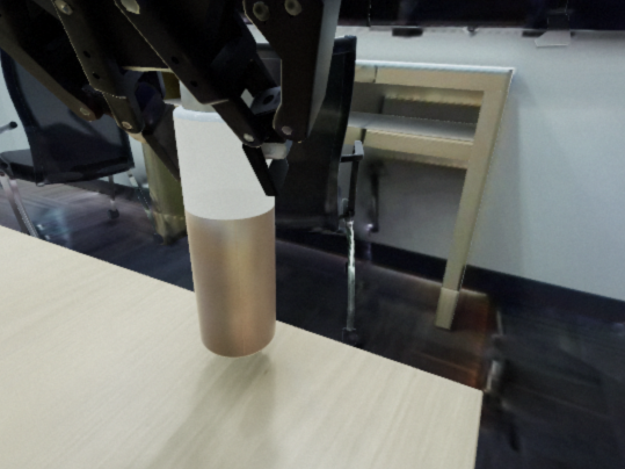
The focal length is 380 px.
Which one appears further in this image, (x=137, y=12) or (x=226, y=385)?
(x=226, y=385)

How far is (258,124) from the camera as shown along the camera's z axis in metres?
0.152

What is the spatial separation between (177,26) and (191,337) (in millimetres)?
215

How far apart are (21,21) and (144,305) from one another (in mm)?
217

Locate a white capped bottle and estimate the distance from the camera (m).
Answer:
[242,286], 0.207 m

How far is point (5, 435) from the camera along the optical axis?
0.667 ft

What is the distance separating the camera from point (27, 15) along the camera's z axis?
147 mm

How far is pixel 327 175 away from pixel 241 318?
913 millimetres

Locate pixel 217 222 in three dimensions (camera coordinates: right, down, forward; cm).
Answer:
(-4.7, -0.6, 19.0)

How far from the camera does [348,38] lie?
859 millimetres

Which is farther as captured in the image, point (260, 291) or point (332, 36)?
point (260, 291)

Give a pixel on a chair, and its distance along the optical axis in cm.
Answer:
(64,151), 153.4 cm

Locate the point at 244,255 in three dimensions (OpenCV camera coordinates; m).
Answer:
(-0.036, 0.011, 0.200)

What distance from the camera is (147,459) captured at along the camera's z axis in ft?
0.634

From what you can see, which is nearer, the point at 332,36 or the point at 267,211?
the point at 332,36

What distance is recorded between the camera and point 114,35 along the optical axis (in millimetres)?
134

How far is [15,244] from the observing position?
40.0 cm

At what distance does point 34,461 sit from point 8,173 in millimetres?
1857

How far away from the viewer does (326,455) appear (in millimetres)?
197
